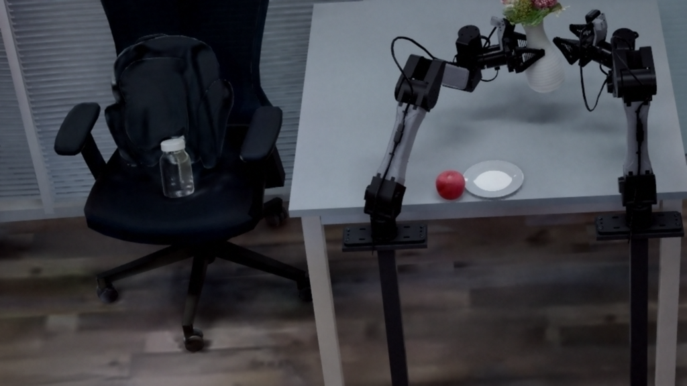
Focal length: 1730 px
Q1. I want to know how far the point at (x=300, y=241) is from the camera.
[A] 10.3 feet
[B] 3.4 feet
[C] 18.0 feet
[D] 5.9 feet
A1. [C] 18.0 feet

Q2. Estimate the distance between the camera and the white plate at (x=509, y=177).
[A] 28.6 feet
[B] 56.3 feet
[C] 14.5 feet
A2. [C] 14.5 feet

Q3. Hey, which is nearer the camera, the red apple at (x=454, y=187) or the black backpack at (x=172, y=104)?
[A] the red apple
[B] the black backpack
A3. [A] the red apple

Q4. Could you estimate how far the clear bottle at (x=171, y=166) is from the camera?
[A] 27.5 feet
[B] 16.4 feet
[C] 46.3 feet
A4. [B] 16.4 feet

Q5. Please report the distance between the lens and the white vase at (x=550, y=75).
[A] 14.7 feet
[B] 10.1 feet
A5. [A] 14.7 feet

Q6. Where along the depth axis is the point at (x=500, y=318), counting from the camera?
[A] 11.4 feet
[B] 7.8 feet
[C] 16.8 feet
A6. [C] 16.8 feet

